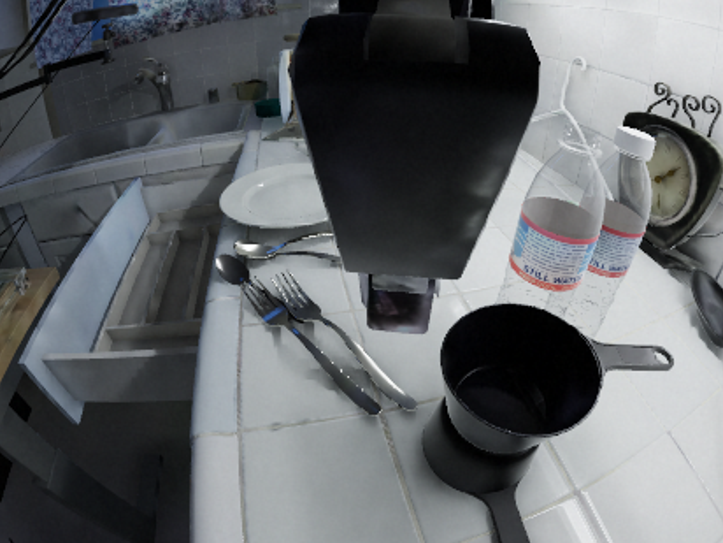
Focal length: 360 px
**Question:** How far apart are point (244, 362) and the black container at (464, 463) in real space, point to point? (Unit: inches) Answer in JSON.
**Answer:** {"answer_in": 7.5}

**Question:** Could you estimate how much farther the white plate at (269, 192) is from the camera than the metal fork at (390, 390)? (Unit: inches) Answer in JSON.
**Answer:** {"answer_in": 10.4}

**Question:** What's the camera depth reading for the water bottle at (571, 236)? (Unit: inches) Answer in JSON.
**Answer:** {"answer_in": 7.3}

